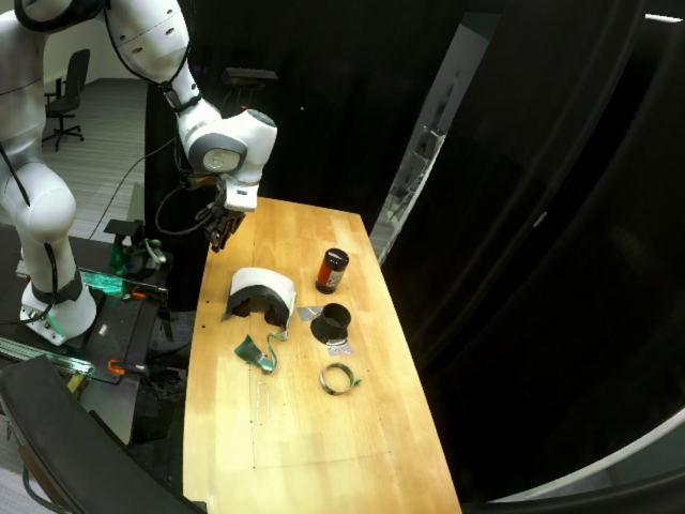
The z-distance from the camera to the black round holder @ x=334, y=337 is 0.78 metres.
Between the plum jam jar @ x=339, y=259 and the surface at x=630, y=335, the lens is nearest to the surface at x=630, y=335.
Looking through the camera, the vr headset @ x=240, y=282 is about 0.75 metres away.
